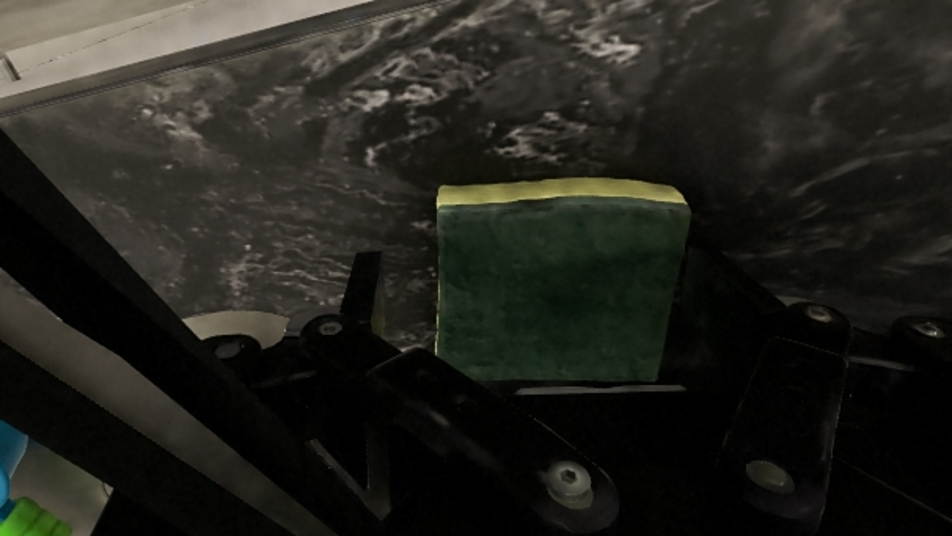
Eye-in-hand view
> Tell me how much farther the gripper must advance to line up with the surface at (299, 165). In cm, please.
1.8
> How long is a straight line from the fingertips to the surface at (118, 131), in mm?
132
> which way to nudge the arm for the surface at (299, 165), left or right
left
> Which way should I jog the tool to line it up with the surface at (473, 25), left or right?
left
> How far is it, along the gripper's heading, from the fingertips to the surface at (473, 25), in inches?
0.4
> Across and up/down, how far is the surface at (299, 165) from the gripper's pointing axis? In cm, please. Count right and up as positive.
(-7.1, 2.6)
